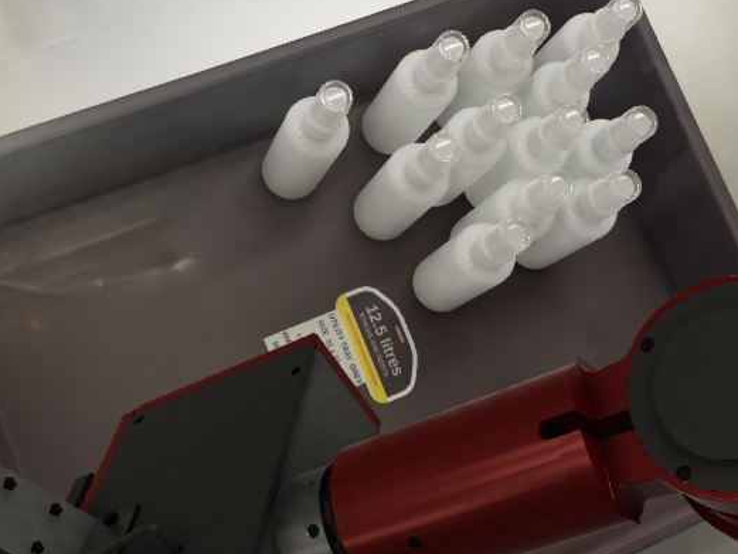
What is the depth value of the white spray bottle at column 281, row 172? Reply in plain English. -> It's 794 millimetres away.
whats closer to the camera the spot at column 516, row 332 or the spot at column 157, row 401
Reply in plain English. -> the spot at column 157, row 401
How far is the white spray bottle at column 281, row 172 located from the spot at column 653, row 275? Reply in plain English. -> About 280 millimetres.
